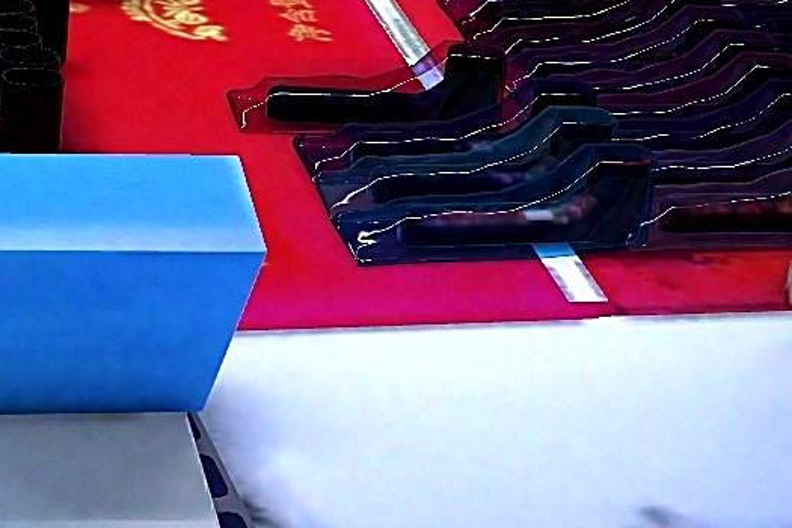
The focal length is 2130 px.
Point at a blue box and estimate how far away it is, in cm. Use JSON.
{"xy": [94, 270], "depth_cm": 83.1}
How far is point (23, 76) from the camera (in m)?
1.137
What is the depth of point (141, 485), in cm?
83.7
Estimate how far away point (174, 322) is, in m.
0.854
